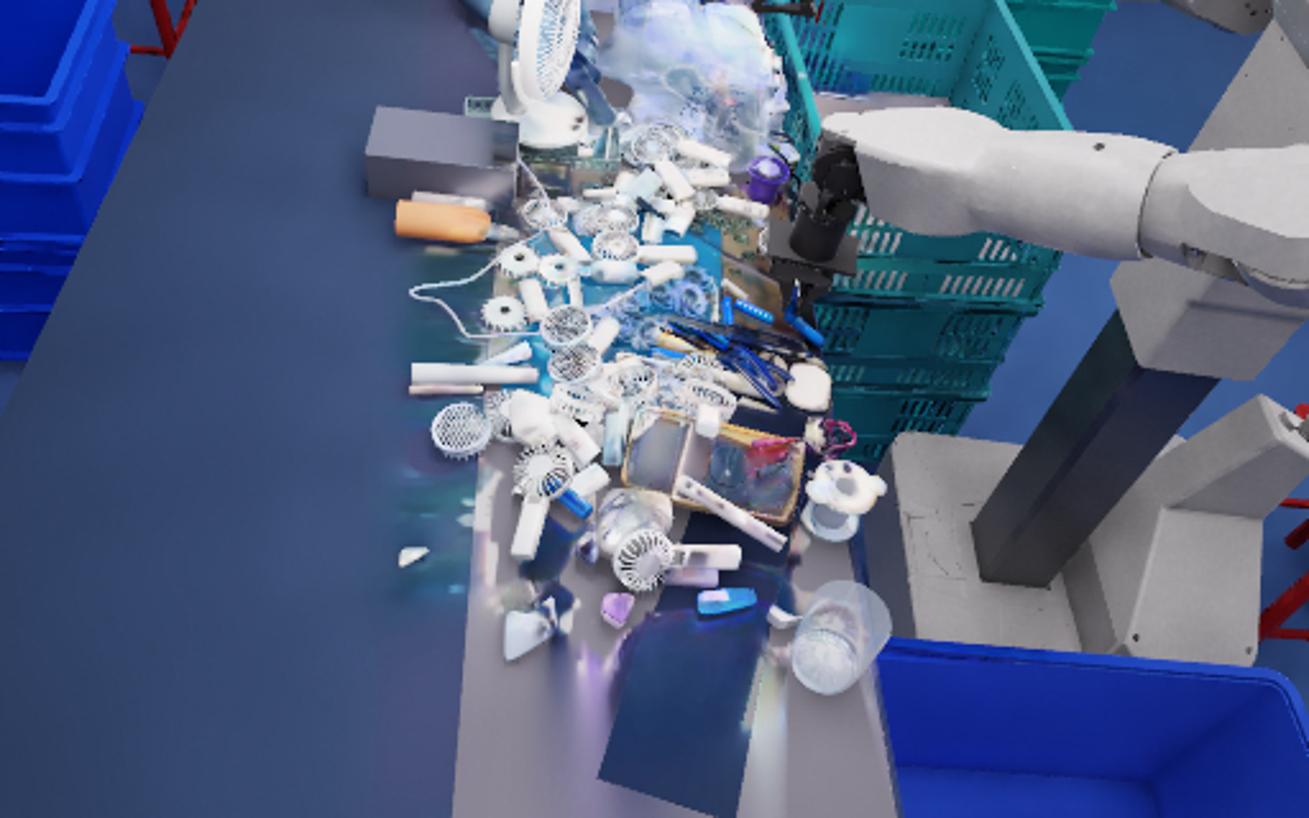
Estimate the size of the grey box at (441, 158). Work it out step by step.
Physical span ~ 19.3 cm
Opposite edges: (365, 150), (518, 167)
Apparent span = sqrt((518 - 365)**2 + (167 - 150)**2) = 154 px
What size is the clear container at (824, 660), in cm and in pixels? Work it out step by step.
Physical span ~ 11.1 cm
Opposite edges: (814, 689), (866, 585)
Apparent span = sqrt((866 - 814)**2 + (689 - 585)**2) = 116 px
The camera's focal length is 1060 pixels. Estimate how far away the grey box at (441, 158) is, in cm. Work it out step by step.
Depth = focal length * physical span / apparent span = 1060 * 19.3 / 154 = 132.8 cm
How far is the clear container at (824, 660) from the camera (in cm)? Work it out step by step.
Depth = focal length * physical span / apparent span = 1060 * 11.1 / 116 = 101.4 cm
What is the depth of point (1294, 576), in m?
2.202
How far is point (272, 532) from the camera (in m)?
1.057
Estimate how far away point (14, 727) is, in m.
0.902
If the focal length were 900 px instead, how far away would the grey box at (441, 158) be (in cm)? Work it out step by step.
Depth = focal length * physical span / apparent span = 900 * 19.3 / 154 = 112.8 cm
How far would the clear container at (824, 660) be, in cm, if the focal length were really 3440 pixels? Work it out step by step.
Depth = focal length * physical span / apparent span = 3440 * 11.1 / 116 = 329.2 cm
